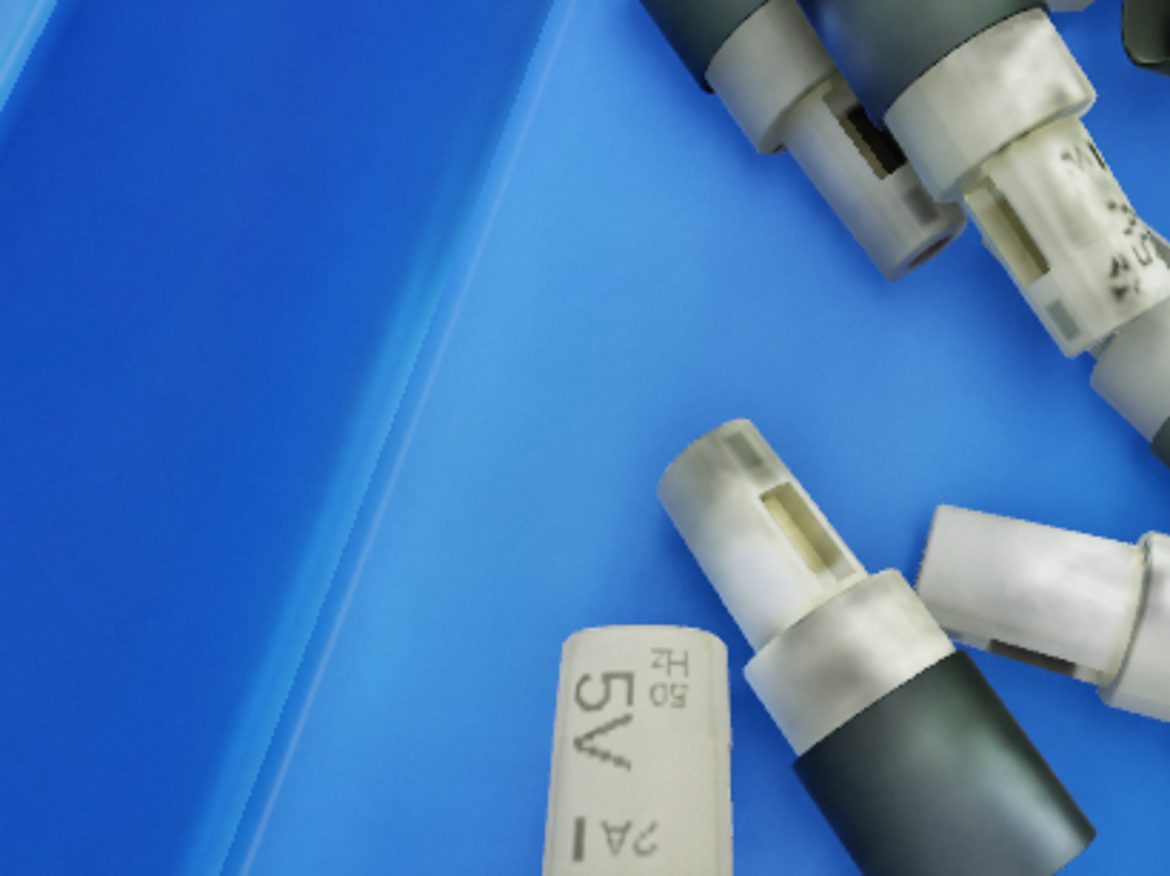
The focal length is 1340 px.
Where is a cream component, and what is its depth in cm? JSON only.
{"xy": [634, 743], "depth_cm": 10.8}
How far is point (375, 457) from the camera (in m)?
0.159
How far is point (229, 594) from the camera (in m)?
0.135
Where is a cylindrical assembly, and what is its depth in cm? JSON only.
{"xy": [940, 794], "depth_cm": 12.8}
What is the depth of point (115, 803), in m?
0.123
